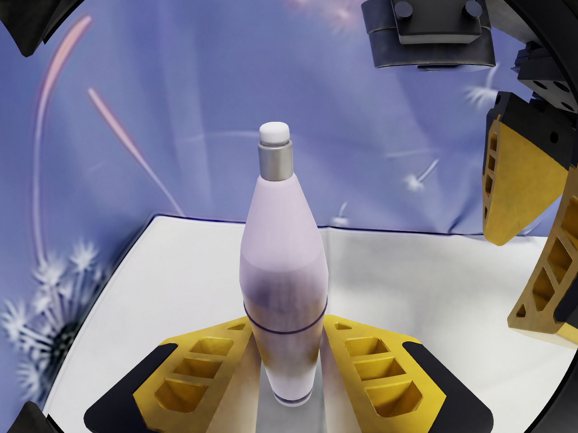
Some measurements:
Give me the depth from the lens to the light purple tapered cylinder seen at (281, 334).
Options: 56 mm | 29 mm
56 mm
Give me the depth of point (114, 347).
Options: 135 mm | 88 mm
135 mm
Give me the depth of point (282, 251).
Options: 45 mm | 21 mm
45 mm
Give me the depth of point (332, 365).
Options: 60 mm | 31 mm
60 mm
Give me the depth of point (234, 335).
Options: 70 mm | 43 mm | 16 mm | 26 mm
70 mm
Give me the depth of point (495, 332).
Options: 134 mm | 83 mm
134 mm
